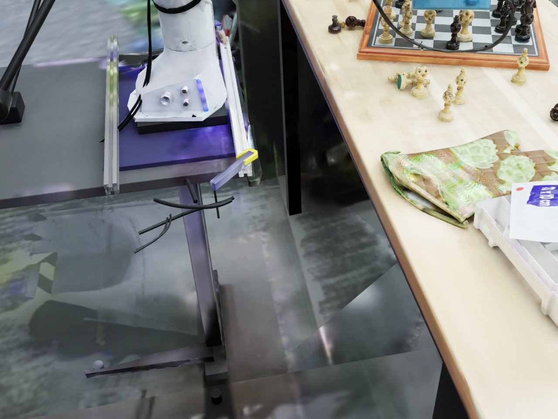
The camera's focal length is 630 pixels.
From where this photo was taken, how far away is the spot at pixel column 550, row 63? Reply in plain English.
=> The range from the camera to the spot at pixel column 550, row 63 is 4.2 feet.
Where along the depth axis is the spot at pixel column 536, row 100, counting from the camera? Reply in plain English.
=> In camera coordinates, the spot at pixel column 536, row 100 has a depth of 3.8 feet.
Report the depth value at the spot at pixel column 362, row 58. Reply in plain English.
=> The distance from the camera to the spot at pixel column 362, row 58 is 4.3 feet.
Of the spot at pixel column 494, row 56 and the spot at pixel column 192, row 250, which sits deeper in the scene? Reply in plain English.
=> Comparing the spot at pixel column 494, row 56 with the spot at pixel column 192, row 250, the object at greater depth is the spot at pixel column 192, row 250.
What's the length of the vector from the spot at pixel column 550, row 63 to the spot at pixel column 192, row 250? Reply in plain English.
=> The 3D distance between the spot at pixel column 550, row 63 and the spot at pixel column 192, row 250 comes to 3.1 feet.
What is the depth value of the spot at pixel column 236, row 151? Reply in plain English.
=> The spot at pixel column 236, row 151 lies at roughly 4.1 feet from the camera.
